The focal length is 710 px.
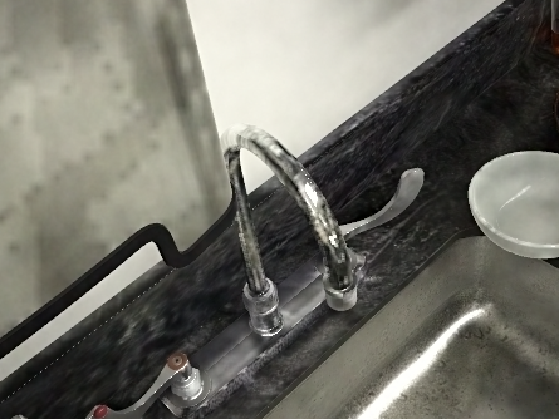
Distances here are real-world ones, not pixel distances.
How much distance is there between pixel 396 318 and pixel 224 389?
0.22 m

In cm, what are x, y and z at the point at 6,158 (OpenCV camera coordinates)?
(-9.9, -1.9, 25.5)

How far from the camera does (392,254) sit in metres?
0.77

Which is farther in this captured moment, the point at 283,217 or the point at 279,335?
the point at 283,217

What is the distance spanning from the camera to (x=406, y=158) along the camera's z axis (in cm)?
86.7

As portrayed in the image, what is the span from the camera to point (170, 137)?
31.7cm

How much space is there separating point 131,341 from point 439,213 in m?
0.37

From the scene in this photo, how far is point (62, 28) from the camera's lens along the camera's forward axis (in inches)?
9.83

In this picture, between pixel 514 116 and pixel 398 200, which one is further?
pixel 514 116

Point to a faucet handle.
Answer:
[400, 202]

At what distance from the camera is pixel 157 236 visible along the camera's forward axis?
335 millimetres

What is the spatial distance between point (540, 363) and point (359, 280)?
24.4 cm

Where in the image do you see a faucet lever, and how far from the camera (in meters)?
(172, 369), 0.623 meters

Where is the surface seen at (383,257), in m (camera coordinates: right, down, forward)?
(0.112, 0.052, 0.764)

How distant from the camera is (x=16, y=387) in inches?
23.22

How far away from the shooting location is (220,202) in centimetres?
36.9

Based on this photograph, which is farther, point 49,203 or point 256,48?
point 256,48

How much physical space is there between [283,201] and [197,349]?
174mm

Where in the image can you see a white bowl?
(523, 195)

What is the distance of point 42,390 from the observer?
1.999ft
